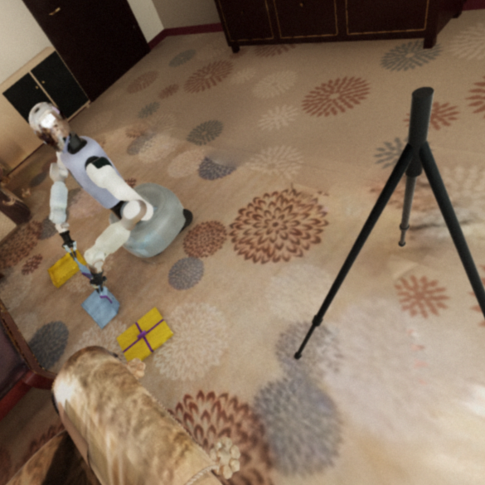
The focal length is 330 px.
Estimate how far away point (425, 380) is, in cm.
127.4
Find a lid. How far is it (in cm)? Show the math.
Location: (137, 336)
Opposite edges: (123, 353), (164, 320)
Size in pixels = √((164 − 123)² + (353 − 320)²) = 53 px
Actual size ≈ 30.4 cm
Depth = focal length × actual size / size in pixels = 330 × 30.4 / 53 = 189.3 cm
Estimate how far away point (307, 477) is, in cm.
125.0
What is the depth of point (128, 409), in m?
0.970
